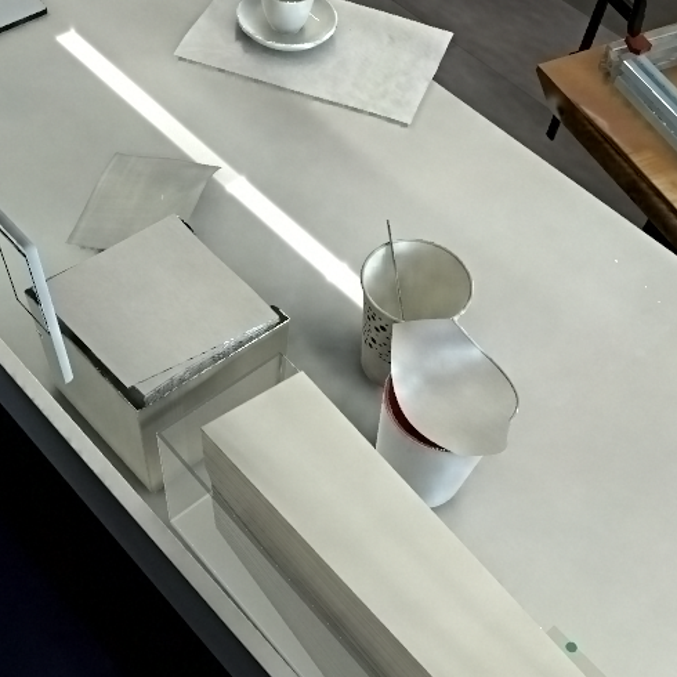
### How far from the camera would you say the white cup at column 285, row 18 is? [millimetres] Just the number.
988

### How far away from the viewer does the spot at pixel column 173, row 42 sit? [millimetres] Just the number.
1000

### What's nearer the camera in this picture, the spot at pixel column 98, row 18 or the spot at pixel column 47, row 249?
spot at pixel column 47, row 249

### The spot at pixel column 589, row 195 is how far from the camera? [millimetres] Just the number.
919

